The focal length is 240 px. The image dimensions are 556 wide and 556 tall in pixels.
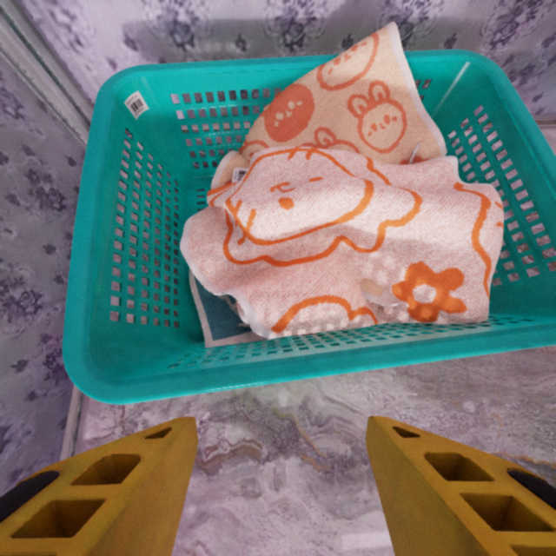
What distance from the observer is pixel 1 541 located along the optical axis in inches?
1.52

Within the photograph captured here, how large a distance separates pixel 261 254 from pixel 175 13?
0.26m

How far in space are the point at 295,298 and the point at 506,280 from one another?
19.1 centimetres

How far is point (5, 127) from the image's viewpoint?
218 mm

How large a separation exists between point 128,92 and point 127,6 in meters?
0.10

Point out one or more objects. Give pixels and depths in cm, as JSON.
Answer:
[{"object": "teal plastic basket", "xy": [137, 372], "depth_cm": 14.6}]

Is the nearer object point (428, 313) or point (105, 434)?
point (428, 313)

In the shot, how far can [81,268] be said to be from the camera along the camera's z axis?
150mm

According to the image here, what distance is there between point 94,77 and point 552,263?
1.877ft

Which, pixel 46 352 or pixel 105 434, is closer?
pixel 105 434

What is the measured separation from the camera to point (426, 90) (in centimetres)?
24.1

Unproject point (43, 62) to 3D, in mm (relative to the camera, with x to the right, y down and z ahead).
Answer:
(-237, -217, 243)

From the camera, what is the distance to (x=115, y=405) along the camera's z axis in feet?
0.73

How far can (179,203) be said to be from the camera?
268 millimetres

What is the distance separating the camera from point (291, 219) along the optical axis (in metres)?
0.16

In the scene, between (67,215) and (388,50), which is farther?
(67,215)

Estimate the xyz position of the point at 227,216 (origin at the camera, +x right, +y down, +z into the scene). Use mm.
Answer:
(-42, -51, 201)

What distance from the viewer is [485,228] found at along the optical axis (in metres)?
0.17
